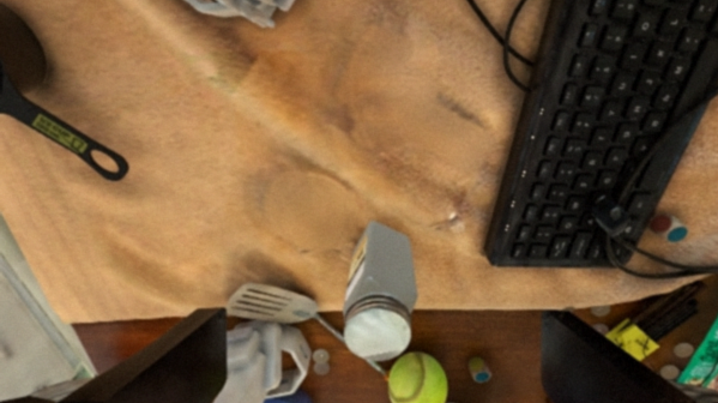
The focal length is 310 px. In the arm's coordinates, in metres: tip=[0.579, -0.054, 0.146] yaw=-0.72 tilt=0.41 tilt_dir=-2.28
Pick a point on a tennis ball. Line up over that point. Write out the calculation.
Tennis ball: at (428, 382)
Spot straight below the gripper: (382, 152)
Offset right in the picture ≈ 0.047 m
Offset up in the picture ≈ -0.231 m
Picture right, in the arm's axes = (cos(yaw), sin(yaw)) = (cos(-0.72), sin(-0.72)) = (0.752, -0.659)
Picture up, in the arm's axes = (-sin(yaw), cos(yaw)) = (0.659, 0.752)
Move = offset right * picture right + offset up * picture up = 0.047 * (0.752, -0.659) + (-0.231) * (0.659, 0.752) = (-0.117, -0.205) m
New position = tip + move = (0.579, -0.054) + (-0.117, -0.205) = (0.462, -0.259) m
Length of the move = sqrt((-0.117)^2 + (-0.205)^2) = 0.236 m
Lined up before the move (within 0.02 m)? 0.236 >= 0.02, so no
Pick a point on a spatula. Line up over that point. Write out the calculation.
Spatula: at (308, 308)
Spot straight below the gripper: (382, 152)
Offset right in the picture ≈ -0.075 m
Offset up in the picture ≈ -0.167 m
Picture right, in the arm's axes = (cos(yaw), sin(yaw)) = (cos(-0.72), sin(-0.72)) = (0.752, -0.659)
Picture up, in the arm's axes = (-sin(yaw), cos(yaw)) = (0.659, 0.752)
Move = offset right * picture right + offset up * picture up = -0.075 * (0.752, -0.659) + (-0.167) * (0.659, 0.752) = (-0.166, -0.076) m
New position = tip + move = (0.579, -0.054) + (-0.166, -0.076) = (0.413, -0.130) m
Length of the move = sqrt((-0.166)^2 + (-0.076)^2) = 0.183 m
Lined up before the move (within 0.02 m)? 0.183 >= 0.02, so no
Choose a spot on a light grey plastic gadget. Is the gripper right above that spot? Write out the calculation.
Light grey plastic gadget: at (246, 360)
Spot straight below the gripper: (382, 152)
Offset right in the picture ≈ -0.127 m
Offset up in the picture ≈ -0.191 m
Picture right, in the arm's axes = (cos(yaw), sin(yaw)) = (cos(-0.72), sin(-0.72)) = (0.752, -0.659)
Picture up, in the arm's axes = (-sin(yaw), cos(yaw)) = (0.659, 0.752)
Move = offset right * picture right + offset up * picture up = -0.127 * (0.752, -0.659) + (-0.191) * (0.659, 0.752) = (-0.221, -0.060) m
New position = tip + move = (0.579, -0.054) + (-0.221, -0.060) = (0.358, -0.114) m
Length of the move = sqrt((-0.221)^2 + (-0.060)^2) = 0.229 m
Lined up (within 0.02 m)? 0.229 >= 0.02, so no
